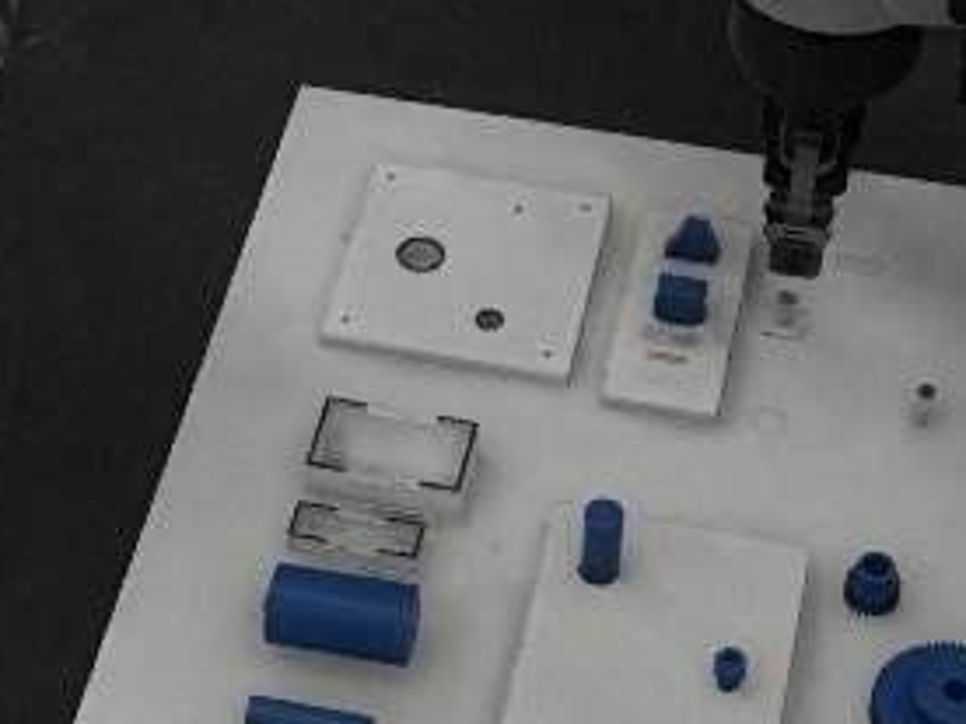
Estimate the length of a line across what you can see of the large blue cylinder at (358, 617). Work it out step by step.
Real size ≈ 6.2 cm
Endpoints: (262, 601), (416, 627)
Size in the image = sqrt((416 - 262)^2 + (627 - 601)^2) = 156 px
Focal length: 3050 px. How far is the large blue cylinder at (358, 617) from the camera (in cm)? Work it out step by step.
Distance = focal length * real size / size in the image = 3050 * 6.2 / 156 = 121.2 cm
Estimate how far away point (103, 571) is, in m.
1.275
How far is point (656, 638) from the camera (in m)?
1.215
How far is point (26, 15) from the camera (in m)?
1.507
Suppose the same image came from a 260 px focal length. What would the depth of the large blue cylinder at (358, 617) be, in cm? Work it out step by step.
Distance = focal length * real size / size in the image = 260 * 6.2 / 156 = 10.3 cm
